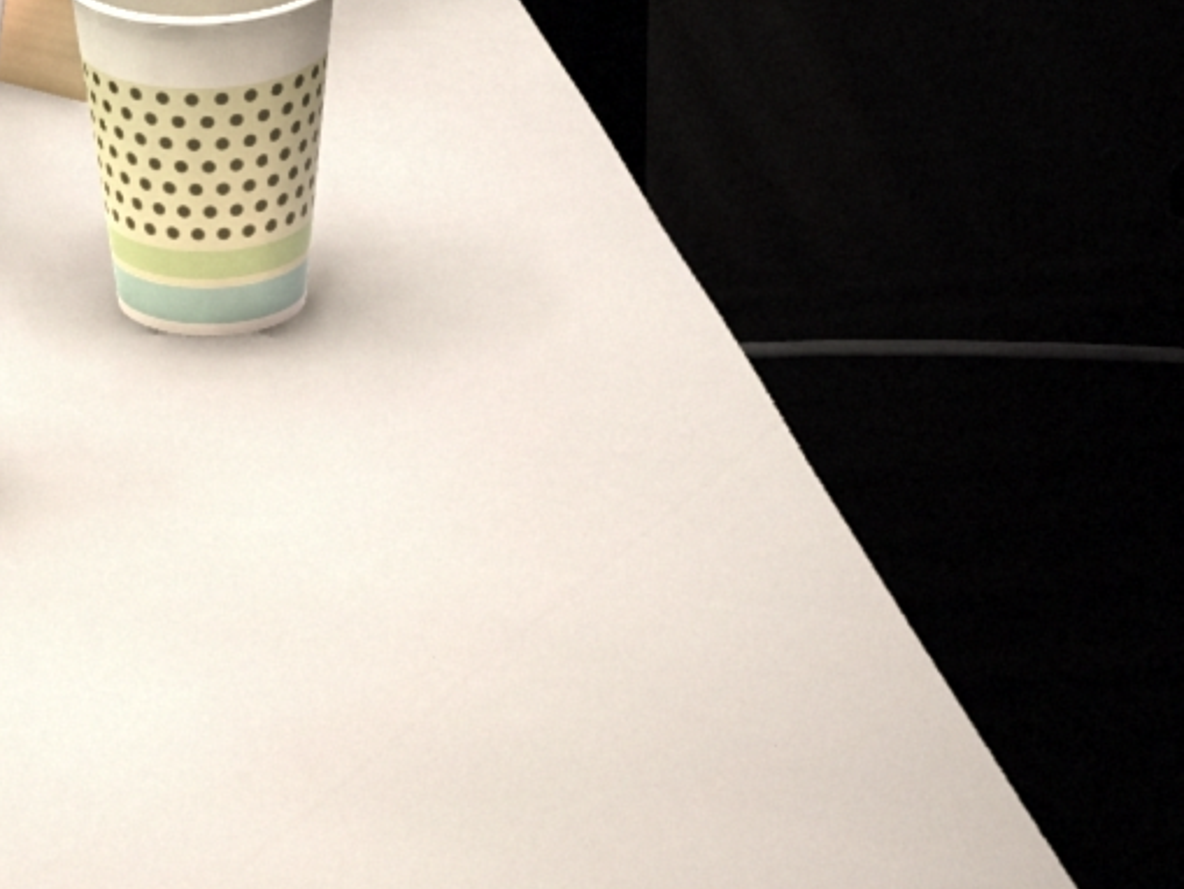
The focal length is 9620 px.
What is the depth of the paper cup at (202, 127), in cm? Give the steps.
Actual size ≈ 7.2 cm
Opposite edges: (93, 127), (321, 127)
Size in the image = 321 − 93 = 228 px
Depth = focal length × actual size / size in the image = 9620 × 7.2 / 228 = 303.8 cm
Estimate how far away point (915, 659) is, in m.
2.842
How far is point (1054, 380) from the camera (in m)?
4.718
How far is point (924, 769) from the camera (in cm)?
277.5
